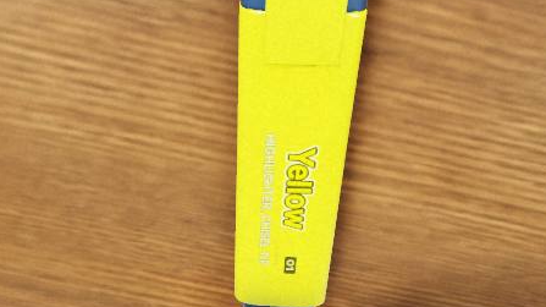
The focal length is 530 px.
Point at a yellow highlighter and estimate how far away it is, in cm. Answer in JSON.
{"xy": [302, 114], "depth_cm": 10.7}
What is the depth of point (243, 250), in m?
0.128
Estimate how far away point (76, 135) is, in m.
0.127
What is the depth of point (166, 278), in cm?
15.0
